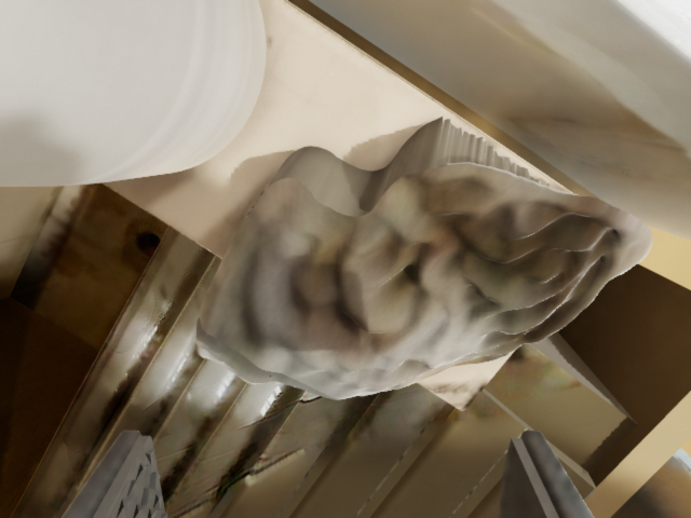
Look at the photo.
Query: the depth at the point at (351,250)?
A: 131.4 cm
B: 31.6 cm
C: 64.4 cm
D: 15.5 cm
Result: D
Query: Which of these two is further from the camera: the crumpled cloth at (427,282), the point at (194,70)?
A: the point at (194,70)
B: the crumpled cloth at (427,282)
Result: B
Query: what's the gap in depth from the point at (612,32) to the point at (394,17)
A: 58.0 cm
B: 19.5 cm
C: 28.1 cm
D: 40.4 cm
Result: B
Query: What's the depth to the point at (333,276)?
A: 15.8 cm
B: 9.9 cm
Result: A
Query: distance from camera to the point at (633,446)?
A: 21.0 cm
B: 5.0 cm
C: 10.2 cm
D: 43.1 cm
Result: A
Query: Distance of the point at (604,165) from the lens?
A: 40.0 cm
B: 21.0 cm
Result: A
